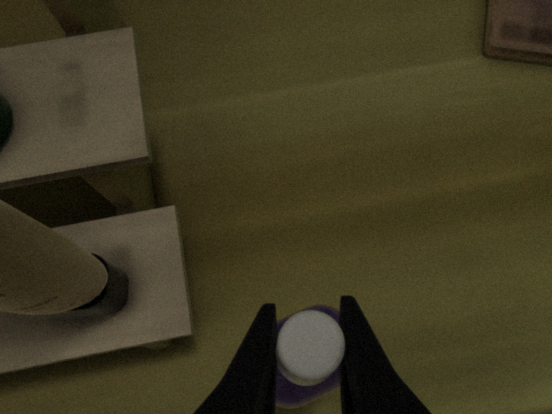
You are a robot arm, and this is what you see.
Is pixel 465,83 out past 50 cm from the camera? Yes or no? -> no
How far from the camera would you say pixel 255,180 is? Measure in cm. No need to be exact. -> 25 cm
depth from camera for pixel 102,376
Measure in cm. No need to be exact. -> 23 cm
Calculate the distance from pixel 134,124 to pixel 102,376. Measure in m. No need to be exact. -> 0.12 m
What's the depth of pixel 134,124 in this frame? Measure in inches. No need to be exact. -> 7 in
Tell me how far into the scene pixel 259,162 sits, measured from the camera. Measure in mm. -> 257 mm
